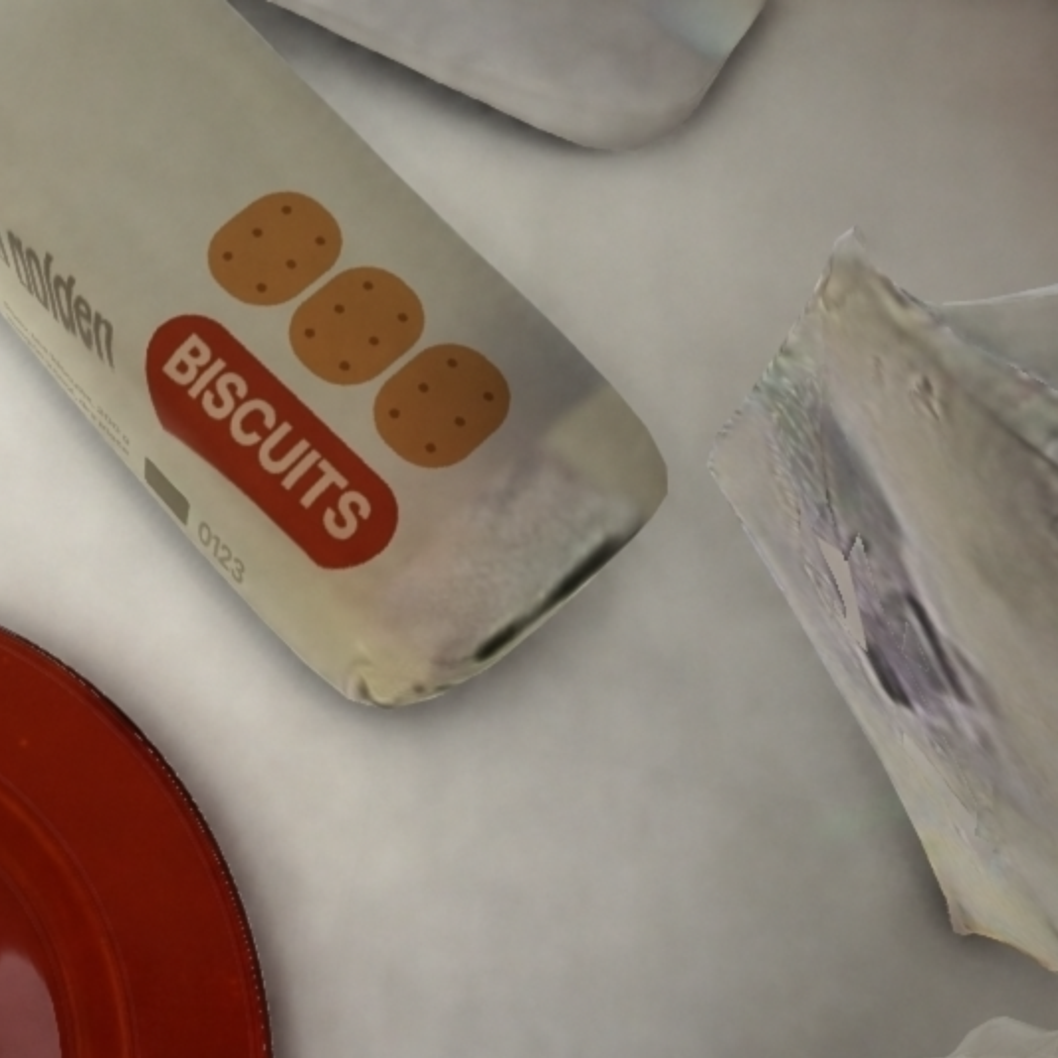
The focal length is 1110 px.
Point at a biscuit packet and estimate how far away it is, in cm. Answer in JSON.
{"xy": [282, 341], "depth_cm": 26.5}
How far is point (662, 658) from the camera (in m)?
0.32
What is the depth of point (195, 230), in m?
0.27
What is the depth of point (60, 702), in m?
0.29
